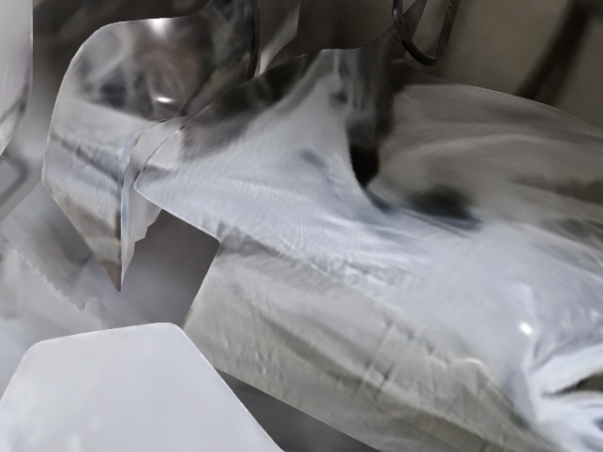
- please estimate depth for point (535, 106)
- Approx. 26.2 cm.
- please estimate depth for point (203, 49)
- Approx. 25.9 cm.
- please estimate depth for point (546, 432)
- Approx. 17.5 cm.
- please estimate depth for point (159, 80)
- Approx. 25.1 cm.
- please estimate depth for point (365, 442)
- Approx. 21.4 cm.
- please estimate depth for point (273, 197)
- Approx. 22.1 cm.
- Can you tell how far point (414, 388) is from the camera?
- Approx. 18.3 cm.
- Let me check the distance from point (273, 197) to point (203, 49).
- Approx. 8.1 cm.
